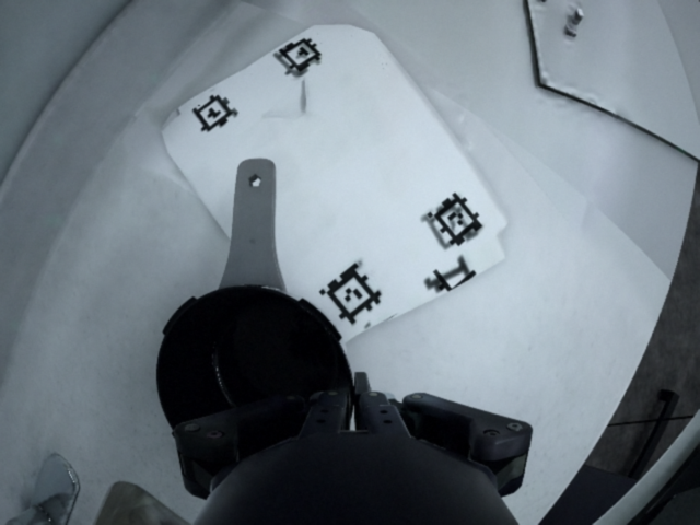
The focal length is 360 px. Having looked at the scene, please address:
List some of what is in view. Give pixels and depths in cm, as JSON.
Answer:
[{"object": "tap base plate", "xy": [62, 477], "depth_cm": 27.0}]

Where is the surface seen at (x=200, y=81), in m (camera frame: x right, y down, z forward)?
(-0.159, -0.192, 0.322)

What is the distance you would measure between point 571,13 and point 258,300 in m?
0.510

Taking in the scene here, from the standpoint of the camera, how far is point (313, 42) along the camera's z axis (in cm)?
32.3

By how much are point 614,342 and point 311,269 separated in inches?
12.54

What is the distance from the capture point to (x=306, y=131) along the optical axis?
31.3cm

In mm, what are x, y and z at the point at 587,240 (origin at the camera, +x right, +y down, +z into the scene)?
(241, -23, 305)

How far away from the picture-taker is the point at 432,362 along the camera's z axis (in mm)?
295

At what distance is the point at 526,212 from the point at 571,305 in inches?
4.00

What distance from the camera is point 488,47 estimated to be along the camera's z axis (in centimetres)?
32.5

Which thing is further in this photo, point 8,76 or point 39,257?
point 39,257

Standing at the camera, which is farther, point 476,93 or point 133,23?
point 476,93

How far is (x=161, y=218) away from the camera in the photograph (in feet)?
1.012

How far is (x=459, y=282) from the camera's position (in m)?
0.300

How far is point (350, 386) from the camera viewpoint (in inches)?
6.92

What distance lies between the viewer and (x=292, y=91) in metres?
0.316

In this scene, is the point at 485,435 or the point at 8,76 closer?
the point at 485,435

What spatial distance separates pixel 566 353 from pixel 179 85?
1.586ft
